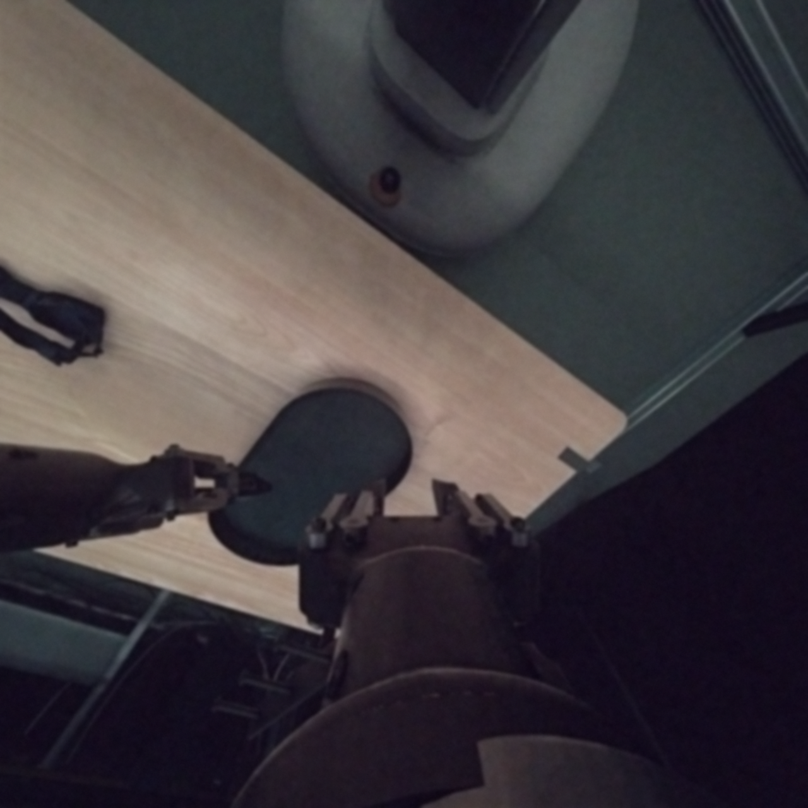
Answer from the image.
Is the target, the dark blue bow tie at <83, 315>, left or right of where the fingers are?
[A] right [B] left

[B]

distance left right from fingers to the point at <297, 561>?
[A] 14.7 cm to the right [B] 14.7 cm to the left

[B]

How far is it, along the gripper's heading, from the fingertips to the point at <297, 561>?
[A] 7.5 cm [B] 16.3 cm [C] 1.6 cm [D] 3.5 cm

[B]

Before grasping the point at <231, 706>, what lateral and vertical alignment move is needed?
[A] 15.3 cm to the right; 20.1 cm down [B] 15.3 cm to the left; 20.1 cm down [C] 15.3 cm to the left; 20.1 cm up [D] 15.3 cm to the right; 20.1 cm up

[B]

